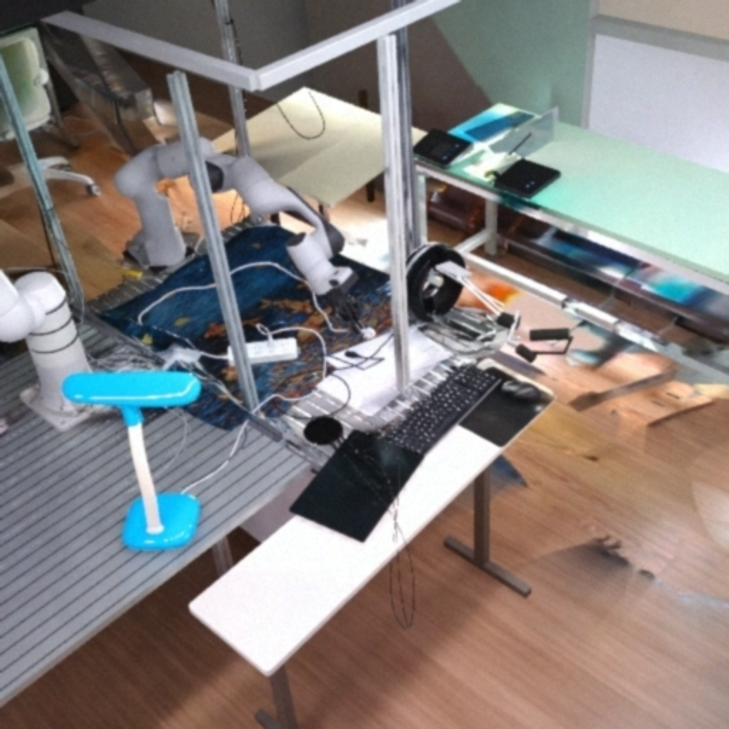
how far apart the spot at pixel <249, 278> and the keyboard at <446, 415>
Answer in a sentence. In the real scene, the spot at pixel <249, 278> and the keyboard at <446, 415> are separated by 0.98 m, point to point.
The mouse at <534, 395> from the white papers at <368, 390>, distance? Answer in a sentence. Taking depth into account, the mouse at <534, 395> and the white papers at <368, 390> are 0.47 m apart.
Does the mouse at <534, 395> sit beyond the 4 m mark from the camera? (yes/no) No.
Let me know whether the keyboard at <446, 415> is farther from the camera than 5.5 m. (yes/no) No.
